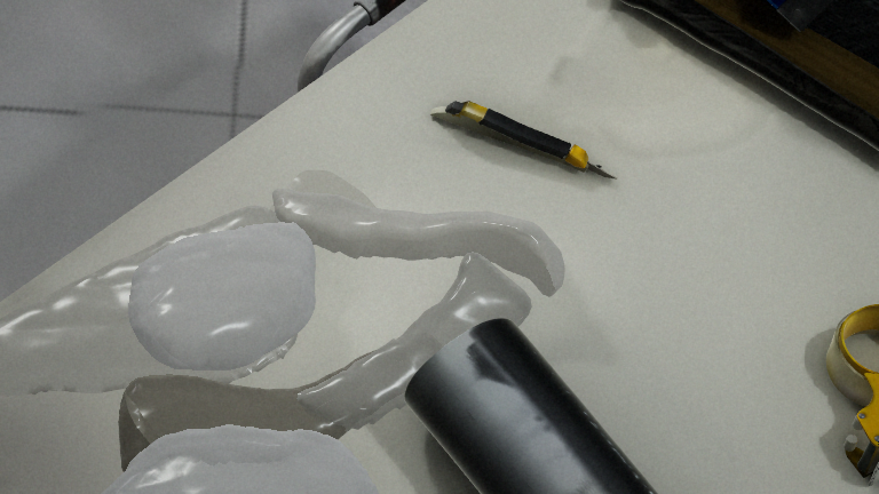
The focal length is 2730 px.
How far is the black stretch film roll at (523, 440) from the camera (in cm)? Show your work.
Actual size ≈ 11.4 cm
Opposite edges: (472, 484), (577, 397)
Apparent size = √((577 − 472)² + (484 − 397)²) = 136 px
Depth = focal length × actual size / apparent size = 2730 × 11.4 / 136 = 228.8 cm
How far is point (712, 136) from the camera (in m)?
2.562
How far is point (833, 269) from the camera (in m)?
2.488
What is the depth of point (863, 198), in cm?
253.5
